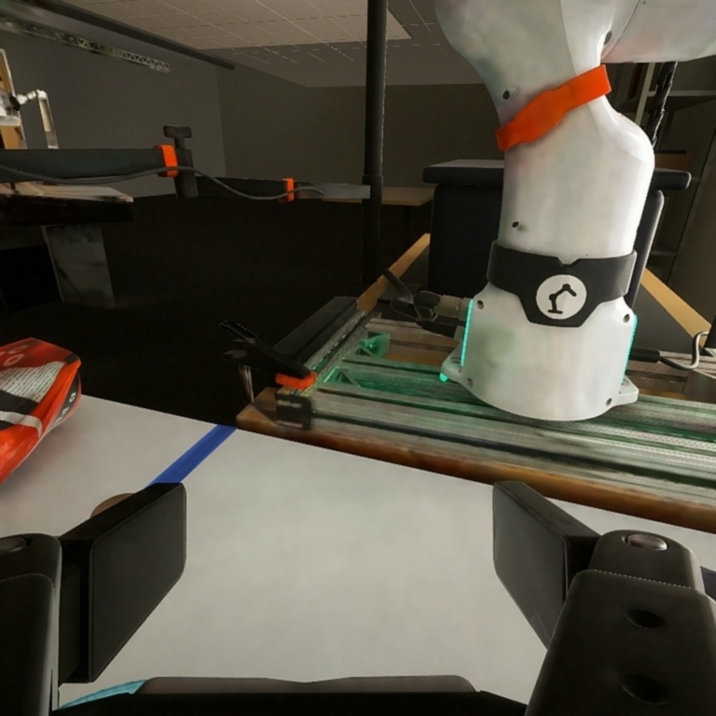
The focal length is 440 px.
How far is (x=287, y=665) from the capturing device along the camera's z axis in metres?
0.250

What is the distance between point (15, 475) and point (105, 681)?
0.771 ft

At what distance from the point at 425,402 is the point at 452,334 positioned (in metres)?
0.089

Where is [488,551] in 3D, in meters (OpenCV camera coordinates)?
(0.096, 0.142, 0.325)

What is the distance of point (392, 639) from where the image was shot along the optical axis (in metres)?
0.264

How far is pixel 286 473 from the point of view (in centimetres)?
40.0

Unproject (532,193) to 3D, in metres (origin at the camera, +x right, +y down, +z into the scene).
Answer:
(0.137, -0.129, 0.347)

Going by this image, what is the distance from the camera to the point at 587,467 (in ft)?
1.261

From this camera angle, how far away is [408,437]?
0.427m

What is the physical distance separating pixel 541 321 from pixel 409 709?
14.54 inches

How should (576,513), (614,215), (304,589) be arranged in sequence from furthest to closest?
(576,513) → (614,215) → (304,589)

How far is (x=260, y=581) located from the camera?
298mm

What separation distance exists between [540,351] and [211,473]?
0.309 m

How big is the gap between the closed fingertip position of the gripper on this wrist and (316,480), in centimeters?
28.9

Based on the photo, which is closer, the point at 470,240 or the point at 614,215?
the point at 614,215

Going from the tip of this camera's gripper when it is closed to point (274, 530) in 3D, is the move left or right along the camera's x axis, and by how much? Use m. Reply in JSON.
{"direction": "left", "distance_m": 0.060}

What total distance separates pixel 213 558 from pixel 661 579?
320 millimetres

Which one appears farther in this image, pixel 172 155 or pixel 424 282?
pixel 424 282

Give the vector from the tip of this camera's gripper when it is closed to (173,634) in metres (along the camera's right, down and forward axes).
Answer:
(-0.106, 0.126, 0.151)

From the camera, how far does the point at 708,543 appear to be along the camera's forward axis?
0.335 m

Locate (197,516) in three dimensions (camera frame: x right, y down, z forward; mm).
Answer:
(-128, 125, 351)

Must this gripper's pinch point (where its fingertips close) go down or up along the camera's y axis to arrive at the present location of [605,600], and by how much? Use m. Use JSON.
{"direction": "up", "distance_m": 0.019}

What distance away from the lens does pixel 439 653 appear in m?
0.257

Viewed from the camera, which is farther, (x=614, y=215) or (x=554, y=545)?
(x=614, y=215)

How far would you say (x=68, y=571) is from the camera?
0.065m

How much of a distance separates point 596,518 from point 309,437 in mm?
267

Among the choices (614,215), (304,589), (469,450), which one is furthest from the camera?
(469,450)
